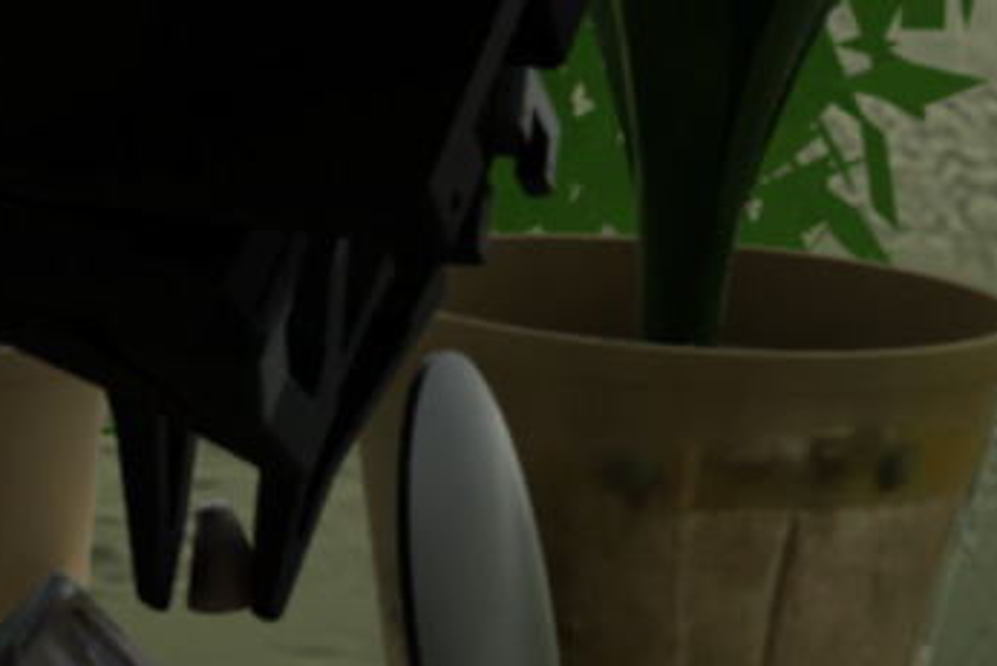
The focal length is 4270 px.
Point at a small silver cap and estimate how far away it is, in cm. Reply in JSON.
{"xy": [220, 537], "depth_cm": 78.0}
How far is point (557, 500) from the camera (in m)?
1.502
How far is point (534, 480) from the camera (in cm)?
150.3
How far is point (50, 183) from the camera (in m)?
0.520
